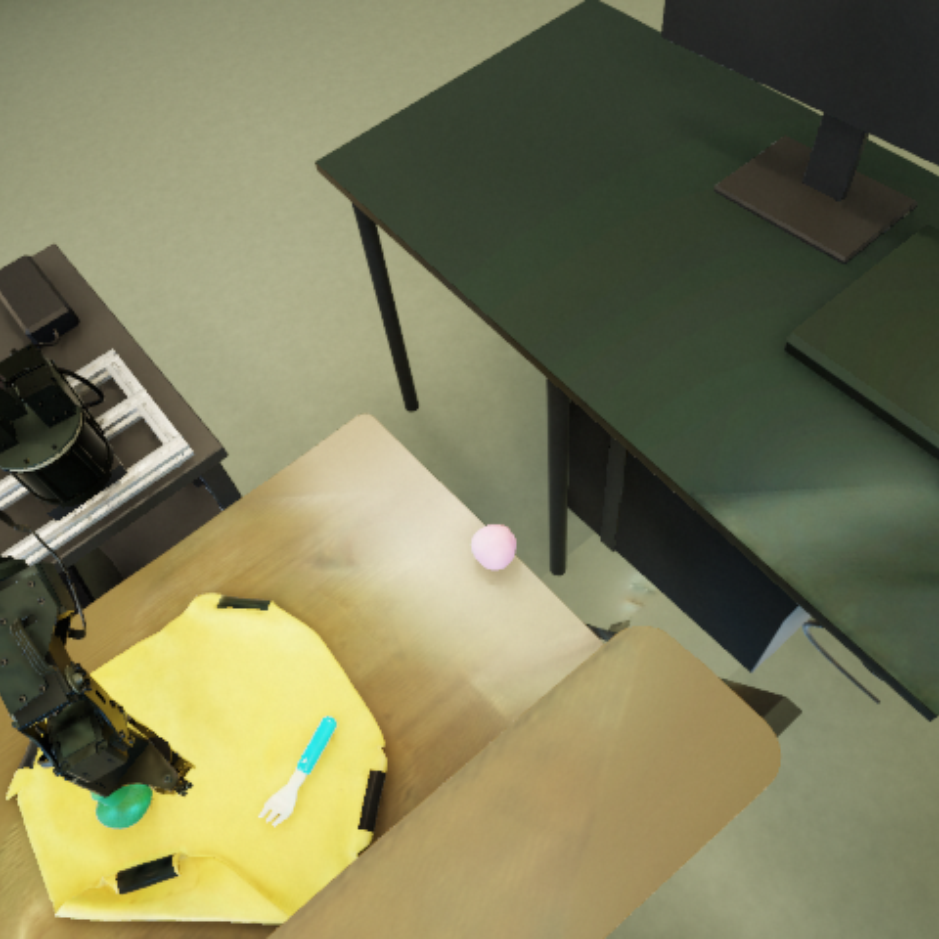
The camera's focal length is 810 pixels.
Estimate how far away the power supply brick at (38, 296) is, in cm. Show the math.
True size ≈ 6.4 cm
Edge pixels: (11, 316), (54, 285)
Size in pixels = √((54 - 11)² + (316 - 285)²) = 53 px
Distance = focal length × true size / size in pixels = 810 × 6.4 / 53 = 97.8 cm
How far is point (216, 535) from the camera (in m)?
0.83
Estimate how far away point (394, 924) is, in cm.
51.0
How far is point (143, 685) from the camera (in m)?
0.75
